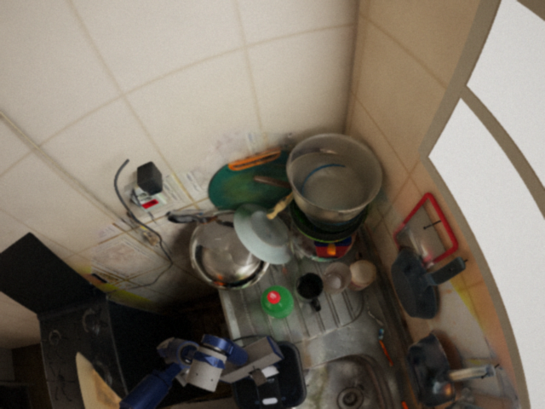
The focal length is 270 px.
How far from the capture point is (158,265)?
1.057 meters

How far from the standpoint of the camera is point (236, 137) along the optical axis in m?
0.631

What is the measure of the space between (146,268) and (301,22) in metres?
1.067

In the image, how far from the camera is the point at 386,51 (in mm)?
413

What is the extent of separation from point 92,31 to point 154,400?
718mm

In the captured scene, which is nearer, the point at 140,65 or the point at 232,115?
the point at 140,65

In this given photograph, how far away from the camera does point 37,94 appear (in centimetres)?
31.6

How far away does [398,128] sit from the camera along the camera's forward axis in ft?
1.569

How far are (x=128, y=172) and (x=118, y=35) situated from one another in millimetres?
341

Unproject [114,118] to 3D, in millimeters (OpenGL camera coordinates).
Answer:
(-314, 172, -445)

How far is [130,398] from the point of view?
39.9 centimetres

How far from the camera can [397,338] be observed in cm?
69.9

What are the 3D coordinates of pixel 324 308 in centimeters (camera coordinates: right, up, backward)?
(16.3, -32.7, -78.7)

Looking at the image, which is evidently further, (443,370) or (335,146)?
(335,146)

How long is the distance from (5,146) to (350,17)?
0.774m

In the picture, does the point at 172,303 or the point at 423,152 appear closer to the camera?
the point at 423,152

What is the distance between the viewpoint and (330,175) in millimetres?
742
